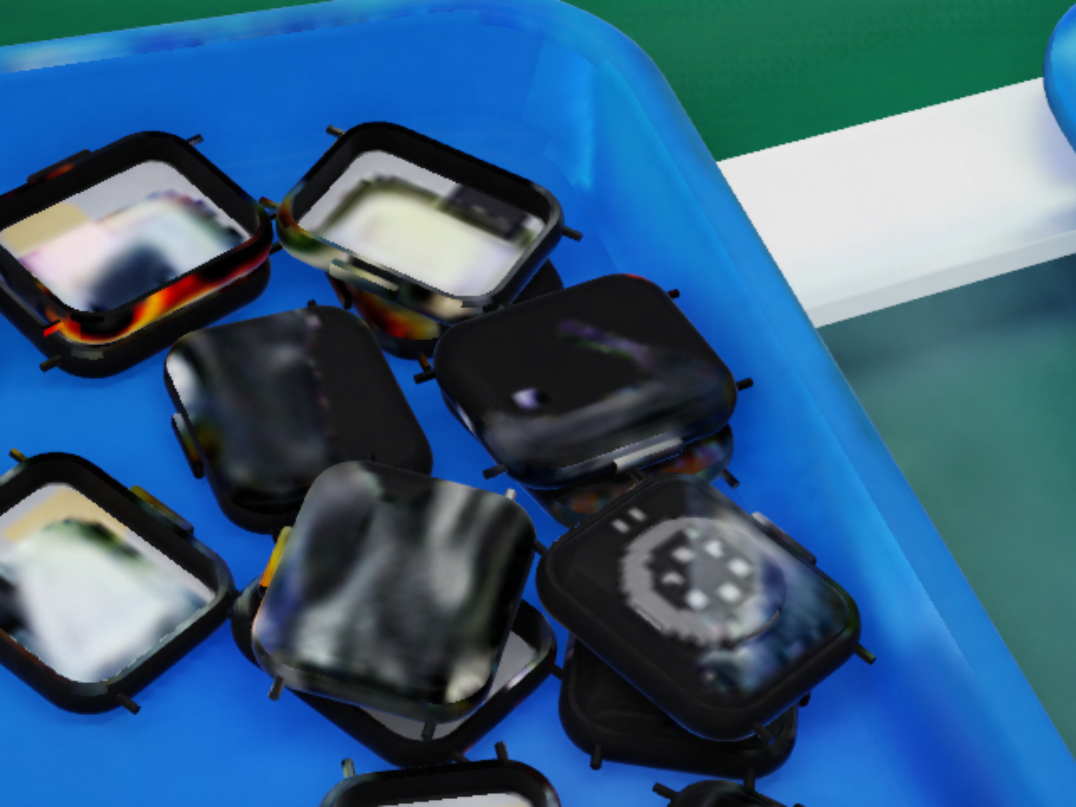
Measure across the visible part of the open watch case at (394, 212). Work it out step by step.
Physical span ≈ 4.4 cm
Opposite edges: (304, 174), (536, 273)
Apparent span = √((536 - 304)² + (273 - 174)²) = 252 px
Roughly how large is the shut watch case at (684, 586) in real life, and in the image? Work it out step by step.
Physical span ≈ 4.3 cm
Opposite edges: (595, 512), (808, 691)
Apparent span = √((808 - 595)² + (691 - 512)²) = 278 px
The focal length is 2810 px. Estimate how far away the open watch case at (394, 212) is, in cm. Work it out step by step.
Depth = focal length × physical span / apparent span = 2810 × 4.4 / 252 = 49.1 cm
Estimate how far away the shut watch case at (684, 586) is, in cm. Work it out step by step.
Depth = focal length × physical span / apparent span = 2810 × 4.3 / 278 = 43.5 cm
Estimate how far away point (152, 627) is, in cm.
42.0
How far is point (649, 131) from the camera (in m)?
0.487
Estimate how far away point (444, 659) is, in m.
0.401
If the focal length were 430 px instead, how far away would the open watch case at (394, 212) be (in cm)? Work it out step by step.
Depth = focal length × physical span / apparent span = 430 × 4.4 / 252 = 7.5 cm
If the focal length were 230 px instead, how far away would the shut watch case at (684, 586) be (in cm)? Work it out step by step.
Depth = focal length × physical span / apparent span = 230 × 4.3 / 278 = 3.6 cm
